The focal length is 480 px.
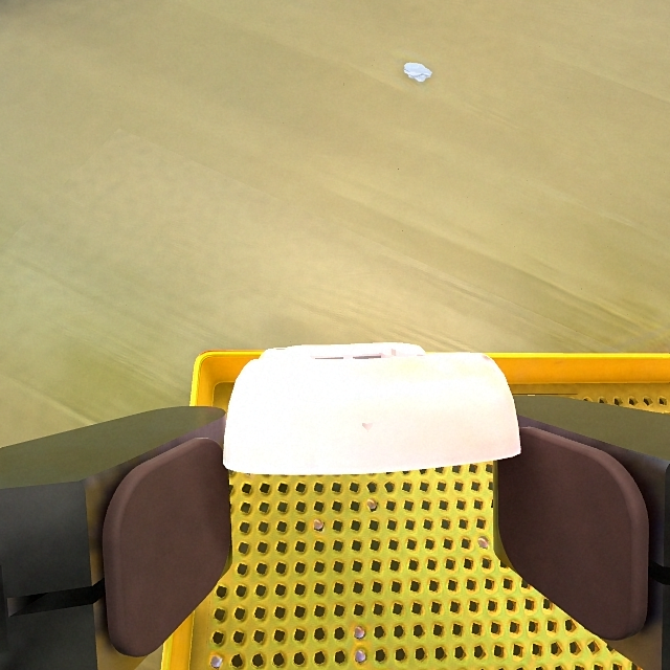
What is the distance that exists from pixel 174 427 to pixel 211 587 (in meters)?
0.031

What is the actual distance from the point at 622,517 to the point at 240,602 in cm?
14.4

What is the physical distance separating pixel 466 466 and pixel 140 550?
151 mm

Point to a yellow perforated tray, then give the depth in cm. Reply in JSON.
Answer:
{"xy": [186, 644], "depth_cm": 15.8}

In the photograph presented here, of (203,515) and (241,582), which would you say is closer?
(203,515)

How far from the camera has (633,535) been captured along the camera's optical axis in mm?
69

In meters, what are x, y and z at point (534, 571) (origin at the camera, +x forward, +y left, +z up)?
(0.089, -0.037, -0.044)

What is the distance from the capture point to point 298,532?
18.2 centimetres

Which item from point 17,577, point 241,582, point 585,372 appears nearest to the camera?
point 17,577

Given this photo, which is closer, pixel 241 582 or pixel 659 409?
pixel 241 582

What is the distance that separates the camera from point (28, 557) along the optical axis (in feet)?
0.213

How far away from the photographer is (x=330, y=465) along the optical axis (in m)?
0.075

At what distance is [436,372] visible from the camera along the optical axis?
0.265 feet

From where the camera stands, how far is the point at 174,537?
0.264 ft

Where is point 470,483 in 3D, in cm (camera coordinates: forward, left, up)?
(19.4, -5.5, -6.0)

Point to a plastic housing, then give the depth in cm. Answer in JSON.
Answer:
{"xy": [337, 405], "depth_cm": 7.7}

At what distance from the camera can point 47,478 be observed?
0.219 feet

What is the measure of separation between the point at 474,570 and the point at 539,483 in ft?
0.374

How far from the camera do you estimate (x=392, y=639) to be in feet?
0.556
